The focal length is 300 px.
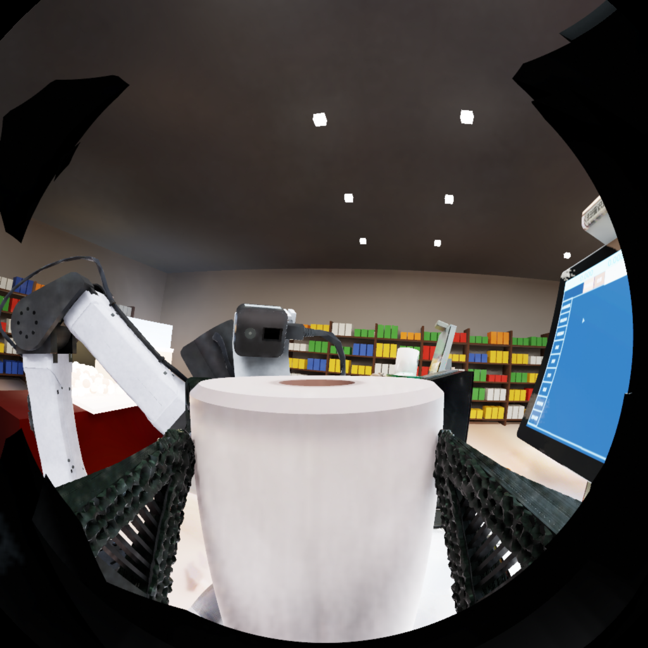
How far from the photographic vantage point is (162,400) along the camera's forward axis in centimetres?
27.6

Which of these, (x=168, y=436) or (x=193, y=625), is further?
(x=168, y=436)

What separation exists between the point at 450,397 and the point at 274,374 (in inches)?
20.89

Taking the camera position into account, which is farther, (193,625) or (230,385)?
(230,385)

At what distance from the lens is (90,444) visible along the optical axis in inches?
49.42

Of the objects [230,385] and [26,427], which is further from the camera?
[26,427]

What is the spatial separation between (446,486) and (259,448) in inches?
2.52

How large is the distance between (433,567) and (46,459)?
1.686ft

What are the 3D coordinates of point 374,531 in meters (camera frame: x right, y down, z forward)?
(0.016, 0.067, 0.078)

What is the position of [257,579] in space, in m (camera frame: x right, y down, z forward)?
(-0.023, 0.090, 0.075)

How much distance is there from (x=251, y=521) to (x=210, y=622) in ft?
0.284

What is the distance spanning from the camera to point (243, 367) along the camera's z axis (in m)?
0.259

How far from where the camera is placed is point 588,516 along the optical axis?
0.8 centimetres

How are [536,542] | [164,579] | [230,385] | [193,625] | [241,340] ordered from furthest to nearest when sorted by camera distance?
1. [241,340]
2. [230,385]
3. [164,579]
4. [536,542]
5. [193,625]

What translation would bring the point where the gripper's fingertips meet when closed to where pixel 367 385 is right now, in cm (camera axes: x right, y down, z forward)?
(2.3, -2.0, 1.9)

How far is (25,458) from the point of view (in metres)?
0.008

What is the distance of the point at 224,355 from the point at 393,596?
25.4 centimetres

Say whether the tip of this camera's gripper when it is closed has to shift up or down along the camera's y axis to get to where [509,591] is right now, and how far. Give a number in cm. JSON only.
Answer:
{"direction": "up", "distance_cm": 3.2}

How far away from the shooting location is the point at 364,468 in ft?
0.260

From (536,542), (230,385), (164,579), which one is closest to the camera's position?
(536,542)

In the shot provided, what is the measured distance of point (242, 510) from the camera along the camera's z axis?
0.080 meters

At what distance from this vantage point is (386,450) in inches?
3.24

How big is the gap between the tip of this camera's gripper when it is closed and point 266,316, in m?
0.148

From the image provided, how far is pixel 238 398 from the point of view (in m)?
0.087

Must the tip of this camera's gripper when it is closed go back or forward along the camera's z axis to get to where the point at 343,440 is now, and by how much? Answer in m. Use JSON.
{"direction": "back", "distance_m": 0.021}

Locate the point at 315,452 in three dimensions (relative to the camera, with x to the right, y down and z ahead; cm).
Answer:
(-0.2, 3.6, 7.8)

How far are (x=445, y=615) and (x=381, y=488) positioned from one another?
30.2 cm
